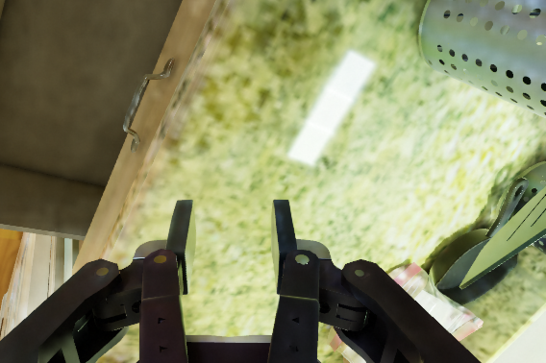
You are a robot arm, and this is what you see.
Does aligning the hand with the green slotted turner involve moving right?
Yes.
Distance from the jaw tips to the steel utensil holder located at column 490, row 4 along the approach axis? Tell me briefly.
Approx. 7.6 inches.
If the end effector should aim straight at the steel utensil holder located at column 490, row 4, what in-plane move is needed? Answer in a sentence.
Shift it 8.1 inches right and 2.9 inches up.
